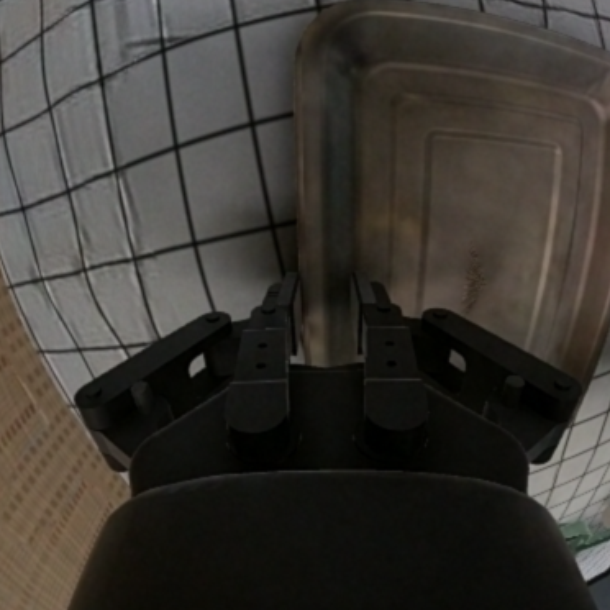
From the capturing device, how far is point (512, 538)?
0.024 metres

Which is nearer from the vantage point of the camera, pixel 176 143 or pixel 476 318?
pixel 176 143

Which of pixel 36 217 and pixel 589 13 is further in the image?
pixel 36 217

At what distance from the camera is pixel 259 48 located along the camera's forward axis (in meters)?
0.123

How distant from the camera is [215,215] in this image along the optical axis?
0.157m

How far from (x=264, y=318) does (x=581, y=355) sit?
0.638 ft

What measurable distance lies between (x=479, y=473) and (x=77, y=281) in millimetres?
207

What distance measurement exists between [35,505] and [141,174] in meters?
0.458

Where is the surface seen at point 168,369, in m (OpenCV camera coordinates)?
(-0.038, 0.018, 0.092)

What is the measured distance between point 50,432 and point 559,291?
58.4cm

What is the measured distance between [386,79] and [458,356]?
147mm

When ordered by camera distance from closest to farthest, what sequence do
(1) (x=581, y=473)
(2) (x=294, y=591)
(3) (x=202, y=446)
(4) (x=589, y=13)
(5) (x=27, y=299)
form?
(2) (x=294, y=591) → (3) (x=202, y=446) → (4) (x=589, y=13) → (5) (x=27, y=299) → (1) (x=581, y=473)

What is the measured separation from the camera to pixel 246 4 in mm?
113

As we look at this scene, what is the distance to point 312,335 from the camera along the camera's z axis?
159 millimetres

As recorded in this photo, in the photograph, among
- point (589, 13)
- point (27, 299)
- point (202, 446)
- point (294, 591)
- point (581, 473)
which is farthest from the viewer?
point (581, 473)

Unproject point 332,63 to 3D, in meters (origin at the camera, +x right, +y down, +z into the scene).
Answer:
(0.009, -0.092, 0.111)

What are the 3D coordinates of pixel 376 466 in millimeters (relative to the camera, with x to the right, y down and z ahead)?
(13, 30, 60)

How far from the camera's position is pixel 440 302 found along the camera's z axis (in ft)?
0.547

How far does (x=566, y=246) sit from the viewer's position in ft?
0.488

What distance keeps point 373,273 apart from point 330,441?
108 mm

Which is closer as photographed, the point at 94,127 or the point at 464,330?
the point at 464,330

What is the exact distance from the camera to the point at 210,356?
4.50 inches

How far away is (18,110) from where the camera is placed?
133 mm
